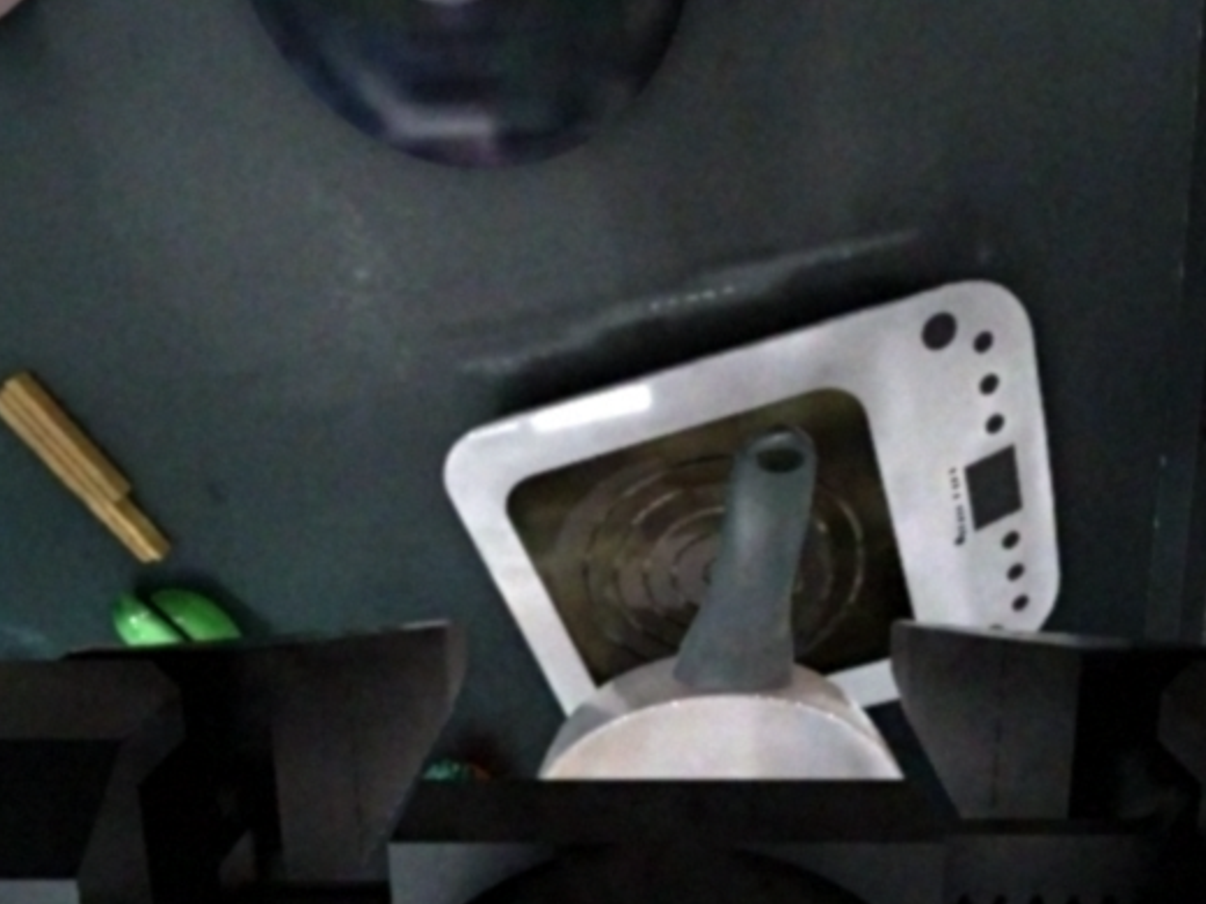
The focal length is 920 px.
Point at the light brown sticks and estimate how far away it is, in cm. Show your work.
Position in the image: (77, 448)
Endpoints: (4, 383), (162, 555)
Size in the image = sqrt((162 - 4)^2 + (555 - 383)^2) = 234 px
Actual size ≈ 7.2 cm
Distance from the camera = focal length * actual size / size in the image = 920 * 7.2 / 234 = 28.3 cm
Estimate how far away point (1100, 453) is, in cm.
32.0
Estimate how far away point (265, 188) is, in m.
0.257
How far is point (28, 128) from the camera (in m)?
0.246
